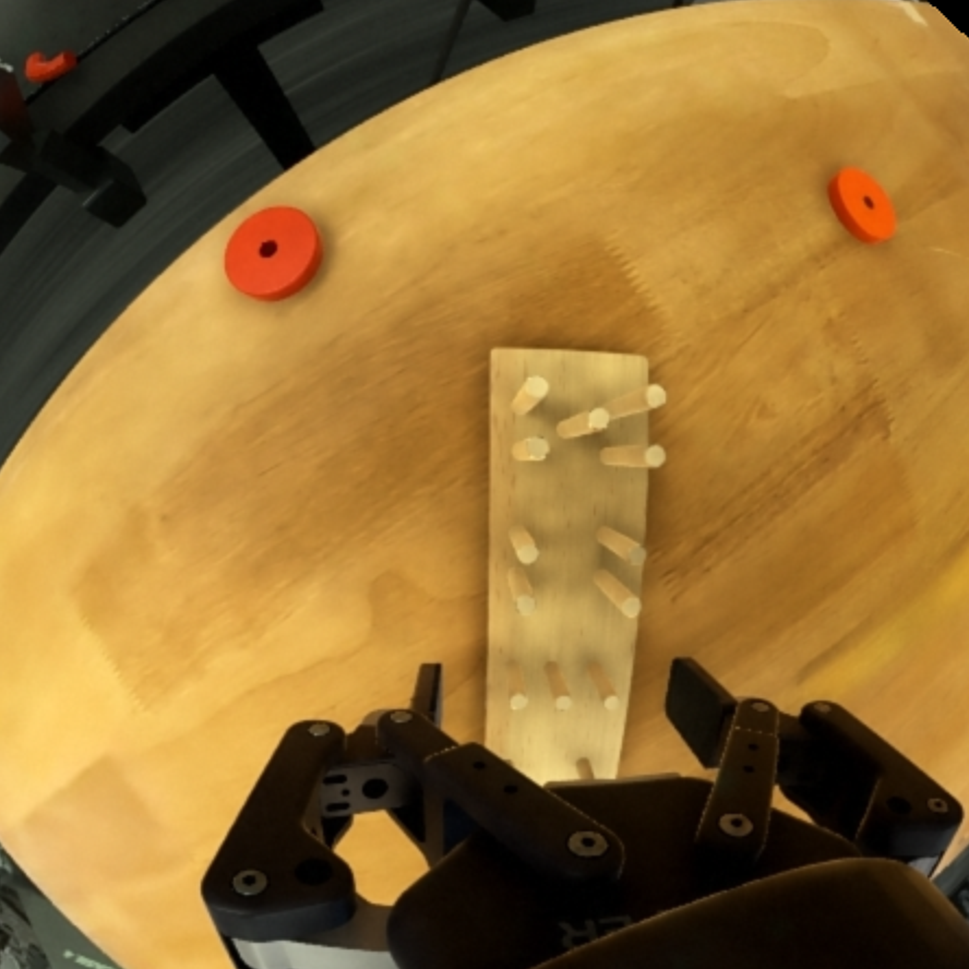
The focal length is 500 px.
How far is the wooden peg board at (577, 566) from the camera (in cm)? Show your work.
Physical size ≈ 5.2 cm
Edge pixels: (489, 565), (643, 567)
Apparent size = √((643 − 489)² + (567 − 565)²) = 154 px
Depth = focal length × physical size / apparent size = 500 × 5.2 / 154 = 16.9 cm
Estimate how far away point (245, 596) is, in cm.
17.9
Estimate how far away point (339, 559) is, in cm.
17.5
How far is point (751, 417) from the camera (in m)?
0.16
